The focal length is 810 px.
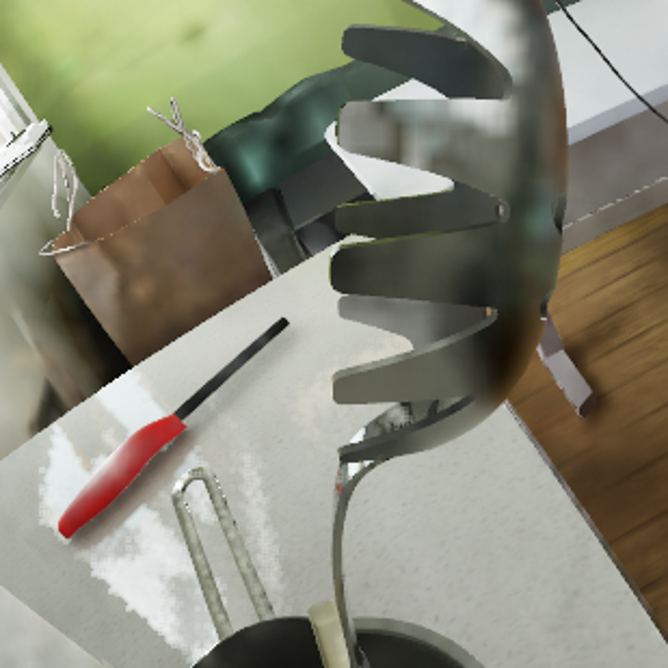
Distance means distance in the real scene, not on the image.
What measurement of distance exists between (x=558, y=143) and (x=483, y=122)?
16 millimetres

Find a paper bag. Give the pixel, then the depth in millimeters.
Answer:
(150, 256), 939 millimeters

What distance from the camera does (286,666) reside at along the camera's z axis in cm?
24.8

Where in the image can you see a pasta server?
(455, 370)

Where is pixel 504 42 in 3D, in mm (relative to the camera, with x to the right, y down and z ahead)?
(20, -37, 96)

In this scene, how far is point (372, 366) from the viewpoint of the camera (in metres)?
0.109

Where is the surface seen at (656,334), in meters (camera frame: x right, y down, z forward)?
(0.796, -0.018, 1.913)

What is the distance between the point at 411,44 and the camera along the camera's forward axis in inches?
5.36

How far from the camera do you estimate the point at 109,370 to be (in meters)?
1.912

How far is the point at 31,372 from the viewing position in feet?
4.885

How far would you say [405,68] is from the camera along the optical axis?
0.459ft

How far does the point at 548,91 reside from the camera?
0.336ft

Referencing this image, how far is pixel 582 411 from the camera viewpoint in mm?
1777
